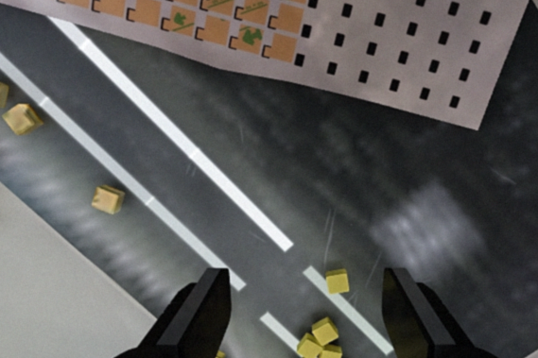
Need to align with the spot at pixel x=150, y=42: what's my horizontal and vertical correction, in m?
Answer: To aim the arm at the spot at pixel x=150, y=42, jog it 0.067 m to the left and 0.094 m up.
What side-to-side motion aligns the claw with the plain yellow block seen at x=340, y=285, in m?
Answer: The horizontal offset in the image from the tool tip to the plain yellow block seen at x=340, y=285 is 0.017 m to the right.
The plain yellow block seen at x=340, y=285 — how far ahead of the fingertips along the approach axis, in m?
Answer: Measured along the approach axis, the fingertips are short of the plain yellow block seen at x=340, y=285 by 0.037 m.
Report the distance the spot at pixel x=150, y=42 lies ahead of the fingertips along the gripper's heading. Measure in m.
Answer: Measured along the approach axis, the fingertips are short of the spot at pixel x=150, y=42 by 0.039 m.
